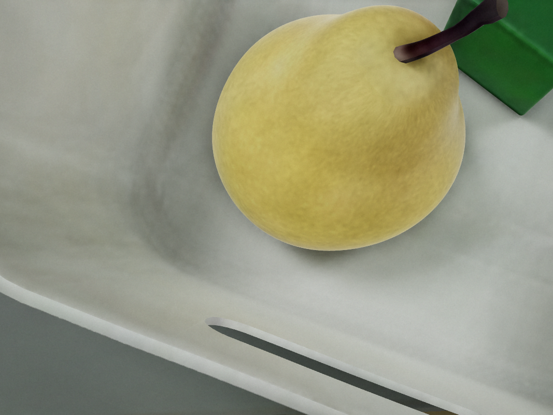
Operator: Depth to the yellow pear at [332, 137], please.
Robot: around 0.125 meters
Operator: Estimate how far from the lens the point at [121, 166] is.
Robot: around 0.184 meters
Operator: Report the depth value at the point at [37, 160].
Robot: around 0.141 meters
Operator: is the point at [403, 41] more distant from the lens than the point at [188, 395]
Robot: no
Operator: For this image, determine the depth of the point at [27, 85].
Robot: around 0.134 meters
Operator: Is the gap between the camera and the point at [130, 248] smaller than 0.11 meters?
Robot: no
